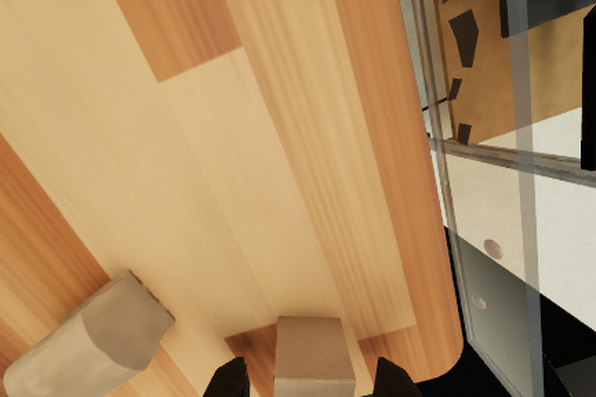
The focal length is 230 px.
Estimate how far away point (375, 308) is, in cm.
10.7
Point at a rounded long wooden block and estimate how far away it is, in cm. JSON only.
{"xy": [98, 356], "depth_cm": 8.0}
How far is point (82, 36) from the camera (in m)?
0.071
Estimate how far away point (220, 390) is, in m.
0.082
